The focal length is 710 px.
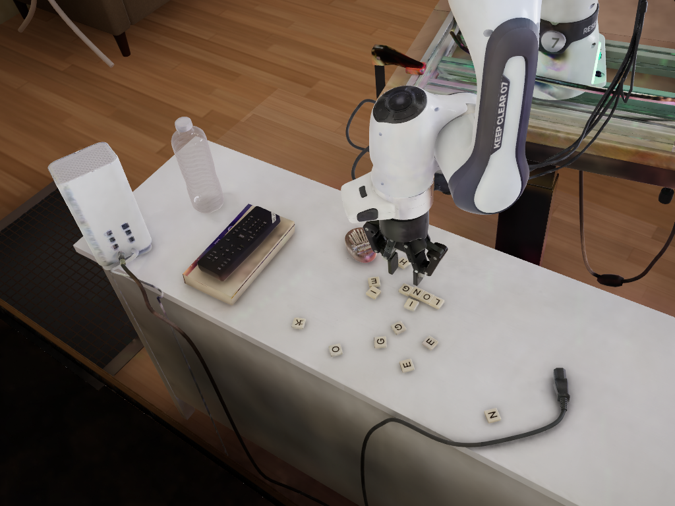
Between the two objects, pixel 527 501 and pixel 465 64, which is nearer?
pixel 527 501

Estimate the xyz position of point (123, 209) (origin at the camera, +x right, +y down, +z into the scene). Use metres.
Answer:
(-0.362, -0.074, 1.198)

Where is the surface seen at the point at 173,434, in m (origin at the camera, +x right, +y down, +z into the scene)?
(-0.402, 0.446, 1.739)

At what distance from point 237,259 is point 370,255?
0.744 ft

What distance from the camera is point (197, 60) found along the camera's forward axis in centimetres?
283.9

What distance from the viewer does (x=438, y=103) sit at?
90.4 cm

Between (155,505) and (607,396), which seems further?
(155,505)

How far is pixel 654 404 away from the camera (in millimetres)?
1003

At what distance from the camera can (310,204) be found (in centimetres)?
133.8

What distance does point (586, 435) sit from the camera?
982mm

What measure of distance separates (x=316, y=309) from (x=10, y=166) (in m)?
1.78

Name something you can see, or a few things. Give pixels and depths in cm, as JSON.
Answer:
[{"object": "black remote control", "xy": [264, 221], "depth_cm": 124.2}, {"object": "black power cable", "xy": [562, 396], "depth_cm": 100.4}, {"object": "clear plastic bottle", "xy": [192, 158], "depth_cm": 123.8}, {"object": "white box", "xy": [106, 200], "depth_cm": 116.8}]

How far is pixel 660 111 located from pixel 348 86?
1.53m

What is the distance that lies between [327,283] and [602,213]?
3.935 ft

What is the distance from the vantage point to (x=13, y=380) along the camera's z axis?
1.89m

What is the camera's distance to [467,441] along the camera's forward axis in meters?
0.99

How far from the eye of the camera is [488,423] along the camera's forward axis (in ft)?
3.30

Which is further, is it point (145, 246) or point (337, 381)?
point (145, 246)
